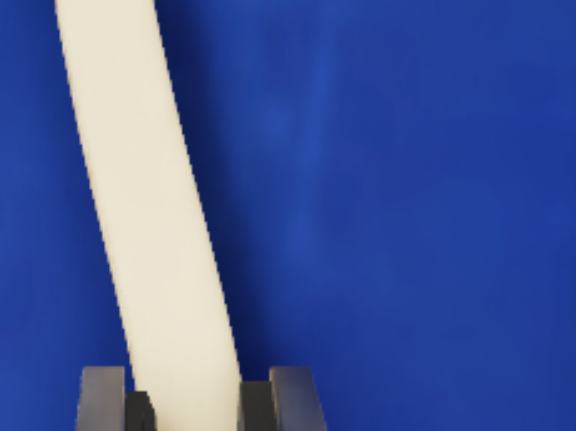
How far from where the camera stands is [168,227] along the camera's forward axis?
0.161m

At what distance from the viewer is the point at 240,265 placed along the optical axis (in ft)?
0.607

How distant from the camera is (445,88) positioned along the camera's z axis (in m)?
0.193

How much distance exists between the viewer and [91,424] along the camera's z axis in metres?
0.145

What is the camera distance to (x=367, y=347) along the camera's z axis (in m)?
0.184

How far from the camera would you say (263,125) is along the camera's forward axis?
0.621 feet

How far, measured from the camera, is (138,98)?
16.5 centimetres

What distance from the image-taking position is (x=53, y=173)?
0.185 metres

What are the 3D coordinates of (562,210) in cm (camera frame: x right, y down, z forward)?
(3.1, -0.1, 19.0)

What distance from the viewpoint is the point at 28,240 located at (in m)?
0.183
